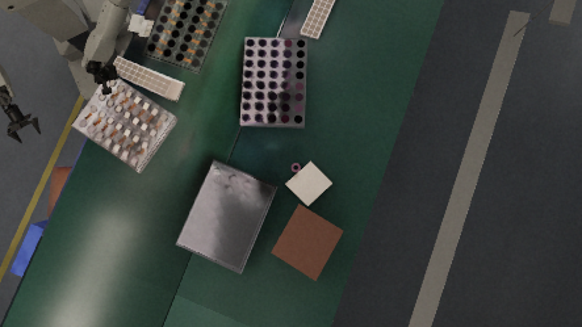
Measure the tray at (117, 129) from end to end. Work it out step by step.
Real size ≈ 42.5 cm
Opposite edges: (90, 97), (157, 144)
Size in the image = √((157 − 90)² + (144 − 97)²) = 82 px
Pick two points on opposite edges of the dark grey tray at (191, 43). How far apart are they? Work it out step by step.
Real size ≈ 32.7 cm
Opposite edges: (157, 15), (213, 39)
Size in the image = √((213 − 157)² + (39 − 15)²) = 61 px
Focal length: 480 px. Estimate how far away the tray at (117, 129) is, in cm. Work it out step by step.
Distance from the camera = focal length × real size ÷ size in the image = 480 × 42.5 ÷ 82 = 248.8 cm
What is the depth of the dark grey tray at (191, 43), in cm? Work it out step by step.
Distance from the camera = focal length × real size ÷ size in the image = 480 × 32.7 ÷ 61 = 257.3 cm
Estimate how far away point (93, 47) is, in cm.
203.8
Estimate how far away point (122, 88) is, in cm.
238.6
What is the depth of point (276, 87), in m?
2.312
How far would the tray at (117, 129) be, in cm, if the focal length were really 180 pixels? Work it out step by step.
Distance from the camera = focal length × real size ÷ size in the image = 180 × 42.5 ÷ 82 = 93.3 cm
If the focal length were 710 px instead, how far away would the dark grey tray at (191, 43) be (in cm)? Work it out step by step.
Distance from the camera = focal length × real size ÷ size in the image = 710 × 32.7 ÷ 61 = 380.6 cm
